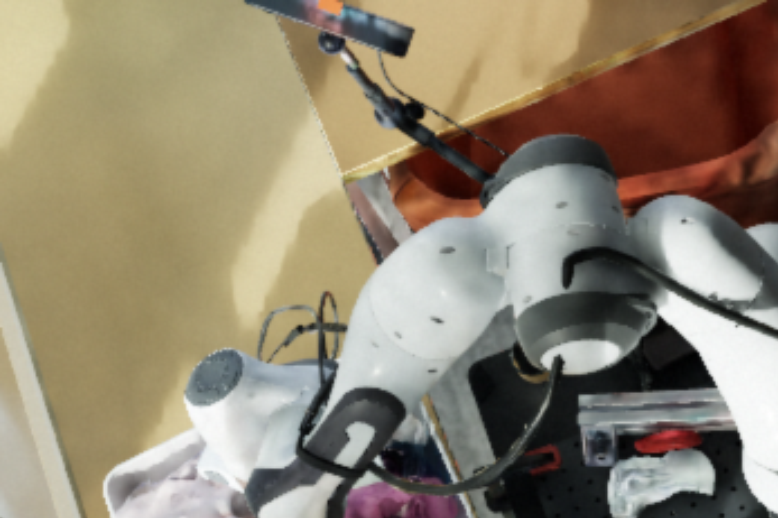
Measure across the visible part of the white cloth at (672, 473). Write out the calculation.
Real span ≈ 12.5 cm
Endpoints: (607, 498), (708, 460)
Apparent span = √((708 - 607)² + (498 - 460)²) = 108 px
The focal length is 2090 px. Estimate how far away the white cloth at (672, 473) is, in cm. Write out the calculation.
Depth = focal length × real span / apparent span = 2090 × 12.5 / 108 = 241.9 cm
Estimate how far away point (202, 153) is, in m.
2.773
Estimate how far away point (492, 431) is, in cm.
253.0
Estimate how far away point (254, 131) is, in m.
2.773
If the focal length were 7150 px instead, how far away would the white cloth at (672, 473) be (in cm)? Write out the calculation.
Depth = focal length × real span / apparent span = 7150 × 12.5 / 108 = 827.5 cm
